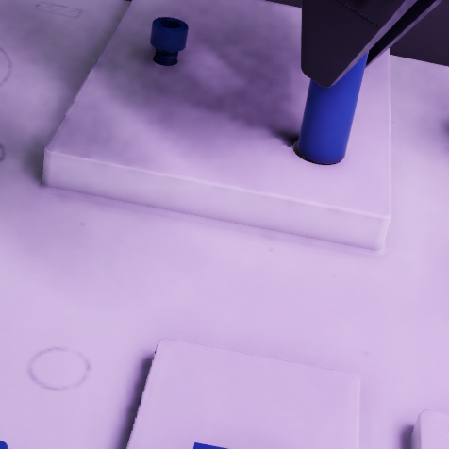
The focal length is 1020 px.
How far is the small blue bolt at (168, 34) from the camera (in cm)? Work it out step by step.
Actual size ≈ 1.7 cm
Edge pixels: (164, 65), (171, 18)
Size in the image = √((171 − 164)² + (65 − 18)²) = 48 px
Distance from the camera = focal length × actual size / size in the image = 1020 × 1.7 / 48 = 36.1 cm
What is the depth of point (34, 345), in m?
0.25
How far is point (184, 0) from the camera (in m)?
0.42
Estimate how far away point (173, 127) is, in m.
0.33
